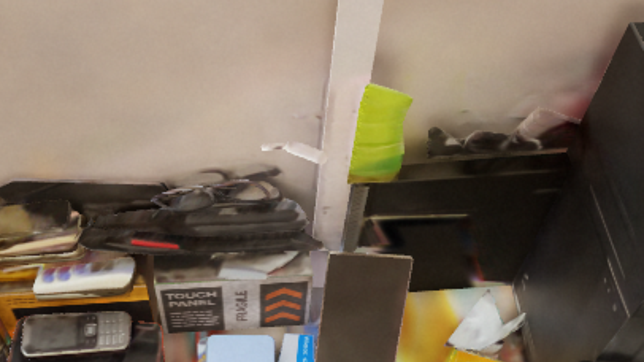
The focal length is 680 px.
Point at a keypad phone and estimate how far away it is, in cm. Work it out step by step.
Pixel: (57, 343)
Edges: (22, 338), (131, 332)
Apparent size = √((131 - 22)² + (338 - 332)²) = 109 px
Actual size ≈ 11.0 cm
Depth = focal length × actual size / apparent size = 680 × 11.0 / 109 = 68.6 cm
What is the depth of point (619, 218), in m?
0.568
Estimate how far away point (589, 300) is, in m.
0.616
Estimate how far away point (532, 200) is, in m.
0.696
